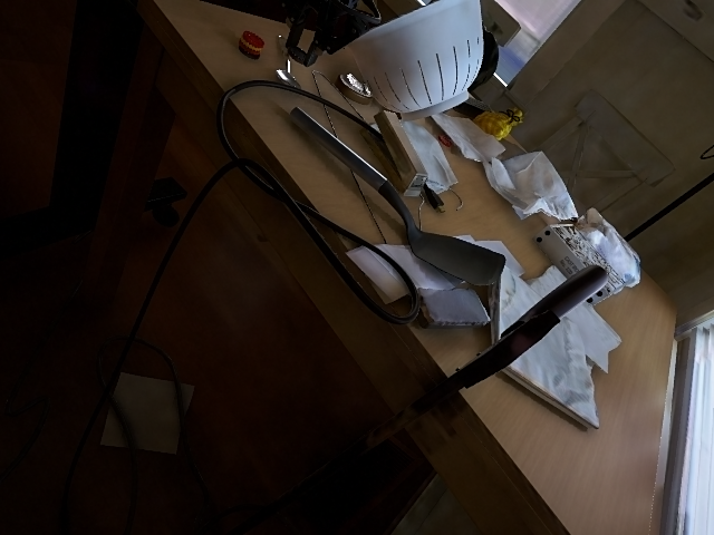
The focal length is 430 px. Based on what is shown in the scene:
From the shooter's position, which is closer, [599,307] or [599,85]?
[599,307]

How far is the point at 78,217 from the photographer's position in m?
0.98

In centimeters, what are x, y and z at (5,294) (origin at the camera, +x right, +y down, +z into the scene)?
(-78.4, 6.1, 95.3)

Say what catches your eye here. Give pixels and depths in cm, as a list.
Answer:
- black cable (64, 515): 77.3 cm
- white bowl (452, 29): 64.1 cm
- crumpled white sheet (534, 181): 86.5 cm
- flat square sheet (151, 427): 94.7 cm

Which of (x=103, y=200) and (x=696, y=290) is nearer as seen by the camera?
(x=103, y=200)

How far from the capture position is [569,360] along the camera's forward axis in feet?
1.81

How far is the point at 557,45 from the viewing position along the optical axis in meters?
1.74

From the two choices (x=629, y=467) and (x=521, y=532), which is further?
(x=629, y=467)

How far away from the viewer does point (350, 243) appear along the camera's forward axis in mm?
478

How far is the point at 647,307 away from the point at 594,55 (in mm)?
1243

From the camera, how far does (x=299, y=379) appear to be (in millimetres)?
1233

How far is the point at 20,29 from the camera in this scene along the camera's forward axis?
1.49 m

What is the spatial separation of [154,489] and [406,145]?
2.764ft

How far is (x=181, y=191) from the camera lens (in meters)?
1.24

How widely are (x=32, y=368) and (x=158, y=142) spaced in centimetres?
56.7

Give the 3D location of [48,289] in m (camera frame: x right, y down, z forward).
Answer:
(-0.728, 0.051, 1.010)

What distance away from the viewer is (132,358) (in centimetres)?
101.7

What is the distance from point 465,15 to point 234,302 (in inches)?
37.58
